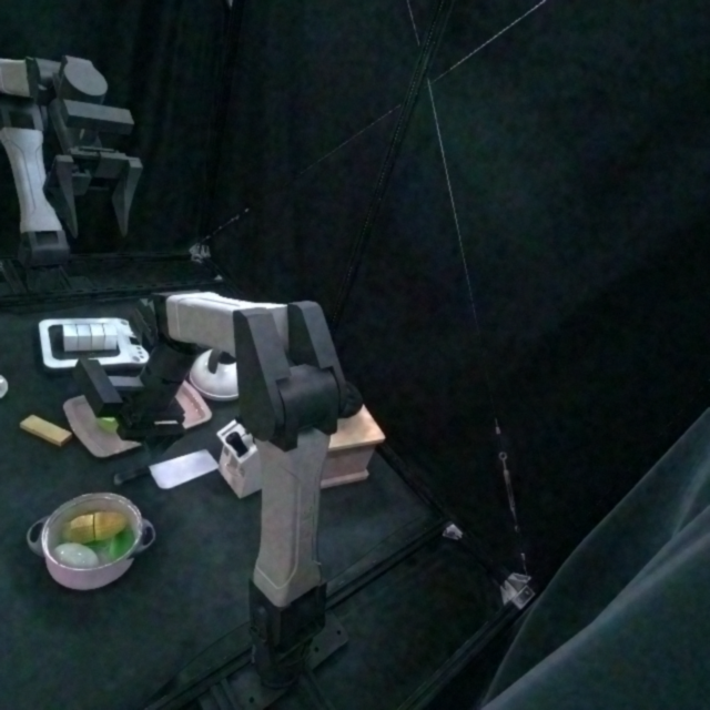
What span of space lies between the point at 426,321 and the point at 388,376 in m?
0.15

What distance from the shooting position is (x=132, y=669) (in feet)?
1.85

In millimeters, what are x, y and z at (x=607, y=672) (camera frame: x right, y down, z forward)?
(16, 20, 30)

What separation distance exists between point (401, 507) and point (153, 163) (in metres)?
1.00

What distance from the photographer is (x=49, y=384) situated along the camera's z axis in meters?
0.87

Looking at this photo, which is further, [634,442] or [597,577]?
[634,442]

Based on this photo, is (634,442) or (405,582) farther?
(405,582)

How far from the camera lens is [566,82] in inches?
25.05

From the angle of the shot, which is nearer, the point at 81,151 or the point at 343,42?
the point at 81,151

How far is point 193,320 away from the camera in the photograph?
0.56 meters

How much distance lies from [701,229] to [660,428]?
0.826ft

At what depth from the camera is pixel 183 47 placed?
1080 millimetres

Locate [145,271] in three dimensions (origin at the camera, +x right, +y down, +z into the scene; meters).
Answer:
(-0.556, -0.223, 1.276)

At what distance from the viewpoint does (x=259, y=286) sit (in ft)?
4.11

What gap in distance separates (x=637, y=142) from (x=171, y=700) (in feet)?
2.81

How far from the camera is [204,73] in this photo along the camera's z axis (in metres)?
1.15

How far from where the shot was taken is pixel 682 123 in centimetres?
55.4
